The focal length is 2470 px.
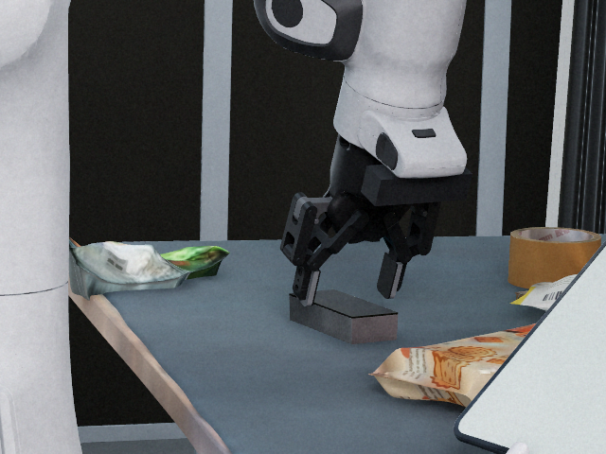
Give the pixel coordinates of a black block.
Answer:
[373,323]

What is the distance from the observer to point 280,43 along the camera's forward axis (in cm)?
208.1

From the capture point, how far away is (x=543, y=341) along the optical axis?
175.2cm

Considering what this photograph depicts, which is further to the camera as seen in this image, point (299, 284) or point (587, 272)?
point (299, 284)

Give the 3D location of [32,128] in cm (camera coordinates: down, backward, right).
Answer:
(-6.1, -152.8, -16.7)

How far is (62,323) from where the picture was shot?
159.1 centimetres

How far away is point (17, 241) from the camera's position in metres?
1.548

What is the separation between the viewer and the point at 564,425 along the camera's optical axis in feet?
5.494

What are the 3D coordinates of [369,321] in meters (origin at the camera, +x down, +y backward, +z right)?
(0.082, -2.142, 0.058)

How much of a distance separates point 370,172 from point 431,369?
0.205m

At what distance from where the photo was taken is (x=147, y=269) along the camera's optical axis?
235.2cm

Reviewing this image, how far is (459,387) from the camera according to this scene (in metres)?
1.885

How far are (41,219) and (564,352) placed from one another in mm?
401

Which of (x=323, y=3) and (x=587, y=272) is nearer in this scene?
(x=587, y=272)

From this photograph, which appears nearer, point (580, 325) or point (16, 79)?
point (16, 79)

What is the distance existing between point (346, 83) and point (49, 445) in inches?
23.42

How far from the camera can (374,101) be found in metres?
2.053

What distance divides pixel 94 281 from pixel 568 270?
458mm
